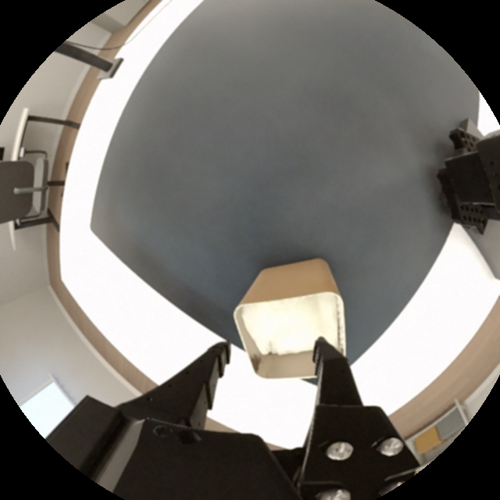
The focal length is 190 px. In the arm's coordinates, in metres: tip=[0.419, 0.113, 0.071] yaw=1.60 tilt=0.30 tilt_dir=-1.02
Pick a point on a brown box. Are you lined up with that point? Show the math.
Brown box: at (287, 277)
Where the gripper would land: (275, 293)
Error right in the picture: about 0.010 m
Error up in the picture: about 0.015 m
Picture right, in the arm's axes = (cos(yaw), sin(yaw)) = (cos(1.60), sin(1.60)) = (-0.029, 1.000)
Picture up, in the arm's axes = (-sin(yaw), cos(yaw)) = (-1.000, -0.029)
Move = error right * picture right + error up * picture up = 0.010 * (-0.029, 1.000) + 0.015 * (-1.000, -0.029) = (-0.015, 0.010) m
New position = tip + move = (0.419, 0.113) + (-0.015, 0.010) = (0.404, 0.123) m
Length of the move = sqrt((-0.015)^2 + 0.010^2) = 0.018 m
Lined up (within 0.02 m)? 0.018 < 0.02, so yes
